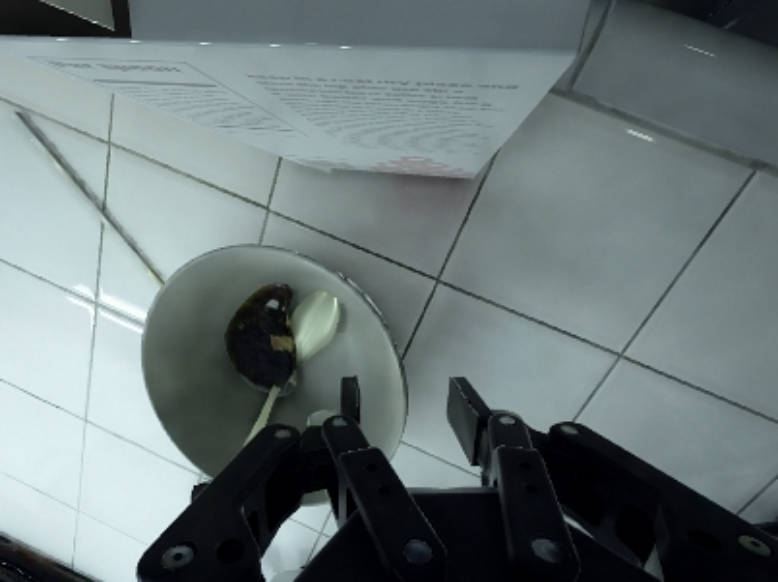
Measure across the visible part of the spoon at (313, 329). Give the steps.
Actual size ≈ 3.0 cm
Edge pixels: (294, 310), (327, 343)
Size in the image = √((327 − 294)² + (343 − 310)²) = 47 px
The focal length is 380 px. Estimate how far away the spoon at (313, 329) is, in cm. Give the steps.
Depth = focal length × actual size / size in the image = 380 × 3.0 / 47 = 24.3 cm
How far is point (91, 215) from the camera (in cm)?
25.5
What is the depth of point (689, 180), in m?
0.180
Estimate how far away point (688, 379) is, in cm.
20.9
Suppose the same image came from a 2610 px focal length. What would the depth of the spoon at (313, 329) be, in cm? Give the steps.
Depth = focal length × actual size / size in the image = 2610 × 3.0 / 47 = 166.6 cm
